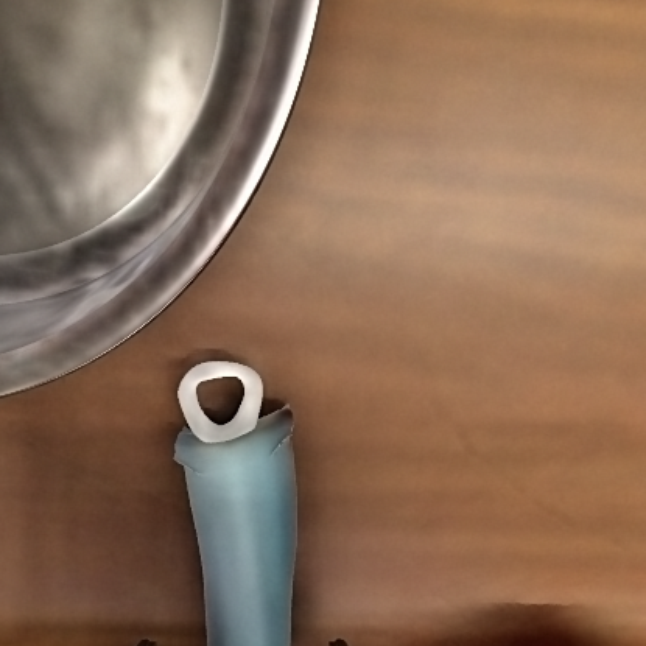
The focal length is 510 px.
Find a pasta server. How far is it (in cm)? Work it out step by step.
Location: (245, 575)
Edges: (199, 543), (296, 539)
Apparent size = sqrt((296 - 199)^2 + (543 - 539)^2) = 97 px
Physical size: about 1.6 cm
Distance from the camera = focal length * physical size / apparent size = 510 * 1.6 / 97 = 8.4 cm
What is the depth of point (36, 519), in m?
0.095
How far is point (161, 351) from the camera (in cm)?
8.3
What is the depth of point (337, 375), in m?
0.085
